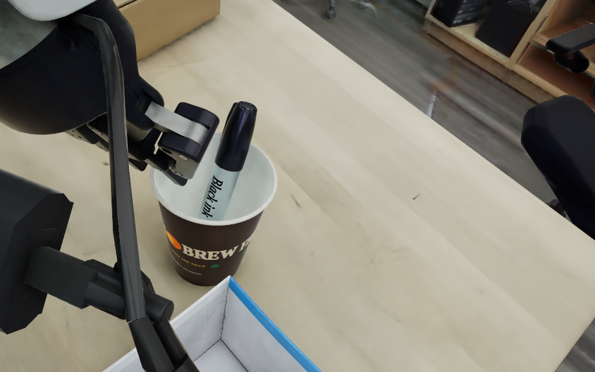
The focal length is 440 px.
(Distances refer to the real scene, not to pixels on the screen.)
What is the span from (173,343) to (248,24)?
2.048 feet

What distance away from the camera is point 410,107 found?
605 mm

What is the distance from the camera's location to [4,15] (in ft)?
0.42

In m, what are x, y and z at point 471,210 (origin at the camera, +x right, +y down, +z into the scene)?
(0.192, 0.027, 0.493)

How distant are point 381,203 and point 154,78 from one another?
0.31 metres

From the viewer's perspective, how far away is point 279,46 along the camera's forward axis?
0.65 metres

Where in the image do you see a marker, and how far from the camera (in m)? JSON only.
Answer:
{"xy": [213, 195], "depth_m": 0.339}

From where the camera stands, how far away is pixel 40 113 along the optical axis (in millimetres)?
175

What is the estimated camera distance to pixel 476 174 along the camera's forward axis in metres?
0.54

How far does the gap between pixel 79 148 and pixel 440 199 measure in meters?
0.39

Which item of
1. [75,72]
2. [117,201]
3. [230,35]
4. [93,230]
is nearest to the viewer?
[117,201]

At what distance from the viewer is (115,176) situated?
12.5cm

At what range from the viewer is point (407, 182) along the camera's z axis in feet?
1.65

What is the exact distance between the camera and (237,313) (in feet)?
0.95

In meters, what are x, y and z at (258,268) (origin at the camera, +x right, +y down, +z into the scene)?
(-0.035, 0.073, 0.391)

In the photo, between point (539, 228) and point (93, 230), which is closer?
point (93, 230)

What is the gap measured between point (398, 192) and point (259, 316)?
0.27 metres

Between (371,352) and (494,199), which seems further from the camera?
(494,199)
